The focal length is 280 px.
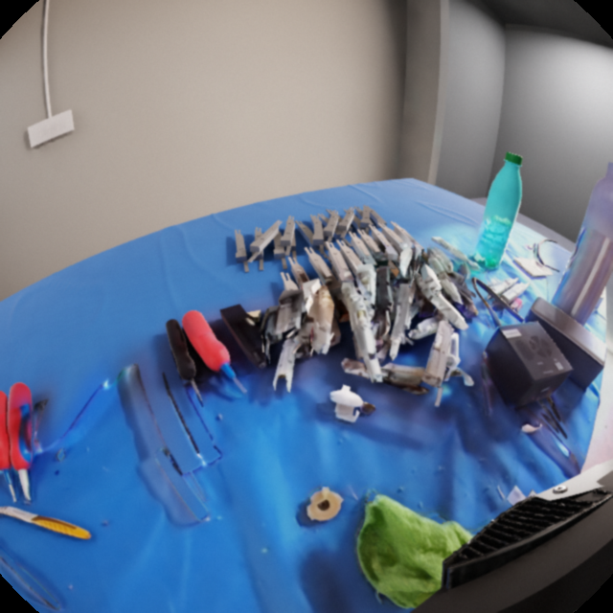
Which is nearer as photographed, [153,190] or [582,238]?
[582,238]

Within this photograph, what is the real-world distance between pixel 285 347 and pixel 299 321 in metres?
0.029

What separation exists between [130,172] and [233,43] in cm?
97.4

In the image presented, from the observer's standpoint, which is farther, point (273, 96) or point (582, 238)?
point (273, 96)

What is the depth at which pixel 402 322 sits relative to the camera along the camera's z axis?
0.937 ft

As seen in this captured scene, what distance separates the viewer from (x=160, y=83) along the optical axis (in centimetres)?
104.2

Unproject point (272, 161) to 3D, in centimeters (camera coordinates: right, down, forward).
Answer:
(-22.6, -96.5, 168.4)

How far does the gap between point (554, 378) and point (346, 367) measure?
0.215 meters

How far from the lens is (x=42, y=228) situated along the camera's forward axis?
3.541 ft

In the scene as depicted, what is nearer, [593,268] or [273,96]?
[593,268]

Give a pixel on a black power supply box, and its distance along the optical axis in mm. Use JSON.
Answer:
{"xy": [526, 345], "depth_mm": 222}

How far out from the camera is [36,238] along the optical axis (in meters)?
1.082

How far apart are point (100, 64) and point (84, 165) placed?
1.919 ft

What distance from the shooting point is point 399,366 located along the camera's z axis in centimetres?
25.0

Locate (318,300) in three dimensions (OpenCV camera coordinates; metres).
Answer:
(0.013, -0.007, 0.305)

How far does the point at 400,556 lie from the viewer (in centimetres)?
11.9

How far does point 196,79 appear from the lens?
112.8 centimetres

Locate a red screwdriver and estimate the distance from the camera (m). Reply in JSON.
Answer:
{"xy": [214, 351], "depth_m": 0.251}

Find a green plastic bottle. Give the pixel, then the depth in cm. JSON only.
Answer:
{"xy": [488, 249], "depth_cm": 41.2}

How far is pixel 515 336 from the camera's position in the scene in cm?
23.2
